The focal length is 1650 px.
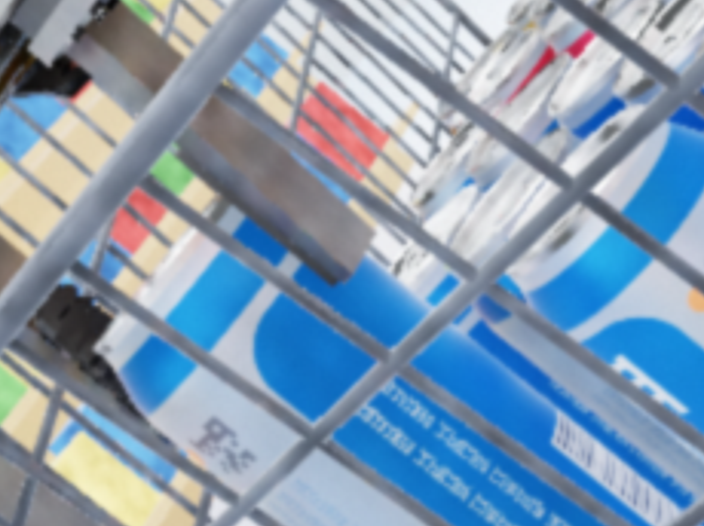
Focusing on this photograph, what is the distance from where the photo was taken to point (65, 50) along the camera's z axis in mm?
363

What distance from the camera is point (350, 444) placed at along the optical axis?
0.372 meters

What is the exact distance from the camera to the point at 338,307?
375 mm

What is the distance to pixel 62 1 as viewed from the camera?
1.136 ft

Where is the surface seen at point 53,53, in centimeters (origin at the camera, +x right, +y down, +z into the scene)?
(-6.5, -4.6, 35.3)

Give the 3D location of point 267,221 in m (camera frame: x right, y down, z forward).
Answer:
(-0.019, -0.009, 0.371)

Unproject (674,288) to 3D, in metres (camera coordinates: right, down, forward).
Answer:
(0.076, 0.006, 0.398)

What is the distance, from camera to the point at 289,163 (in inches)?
14.98

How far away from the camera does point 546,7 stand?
0.711 meters

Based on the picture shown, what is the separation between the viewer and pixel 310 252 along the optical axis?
14.62 inches

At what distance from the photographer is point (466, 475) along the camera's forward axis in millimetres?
376

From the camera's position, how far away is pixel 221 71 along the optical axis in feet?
0.937
